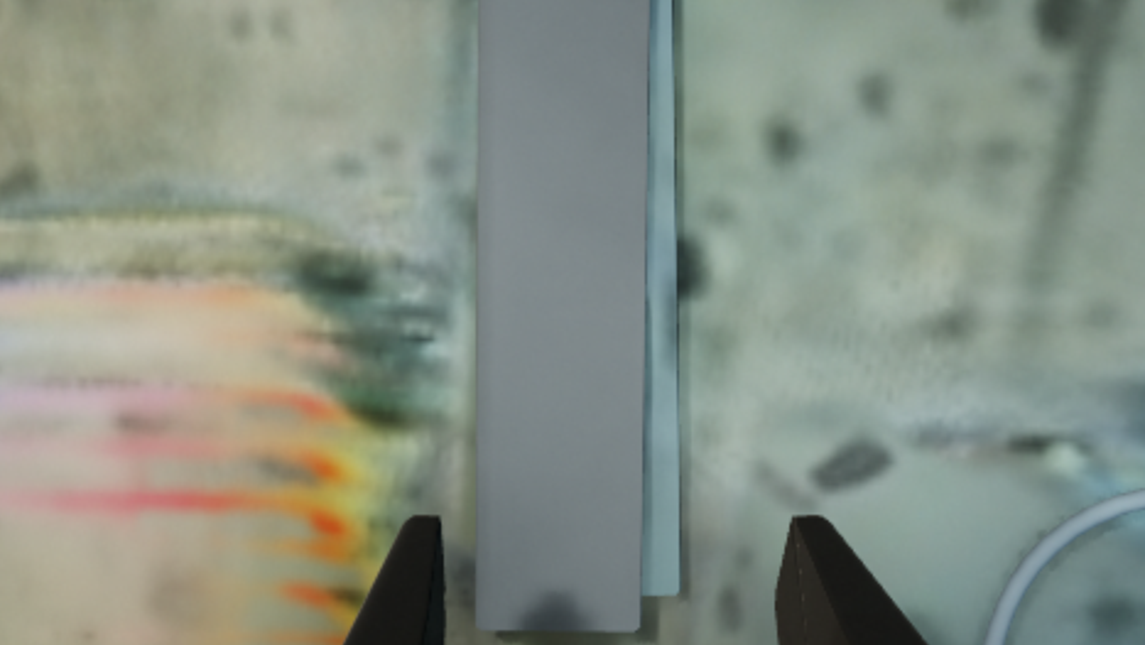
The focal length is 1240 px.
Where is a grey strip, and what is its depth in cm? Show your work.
Position in the image: (574, 523)
Endpoints: (478, 157), (646, 158)
Apparent span = √((646 − 478)² + (158 − 157)²) = 168 px
True span ≈ 1.9 cm
Distance from the camera = focal length × true span ÷ apparent span = 1240 × 1.9 ÷ 168 = 14.0 cm
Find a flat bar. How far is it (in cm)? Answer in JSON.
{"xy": [655, 332], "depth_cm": 14.0}
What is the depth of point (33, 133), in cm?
14.0
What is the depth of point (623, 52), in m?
0.14
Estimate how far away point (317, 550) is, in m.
0.14
